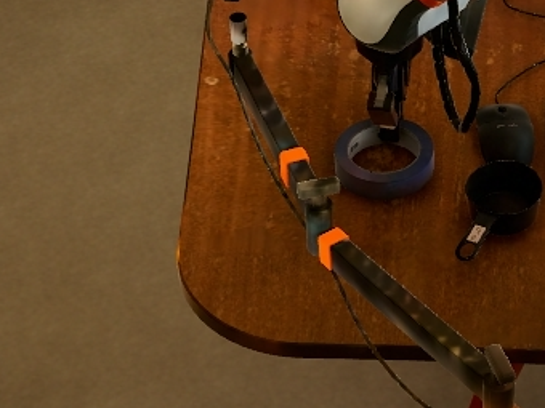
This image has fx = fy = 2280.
Operator: What depth would a depth sensor at the camera report for the blue tape roll near x=420, y=170 (m)?
Robot: 2.47m
Operator: What depth would a depth sensor at the camera report for the spot at pixel x=278, y=10 (m)?
Robot: 2.73m
Operator: What depth would a depth sensor at the camera report for the black cup near x=513, y=197 (m)?
Robot: 2.47m
Operator: What depth would a depth sensor at the camera report for the spot at pixel x=322, y=77 (m)?
Robot: 2.63m
Operator: What depth would a depth sensor at the camera report for the spot at pixel x=528, y=304 (m)?
Robot: 2.36m
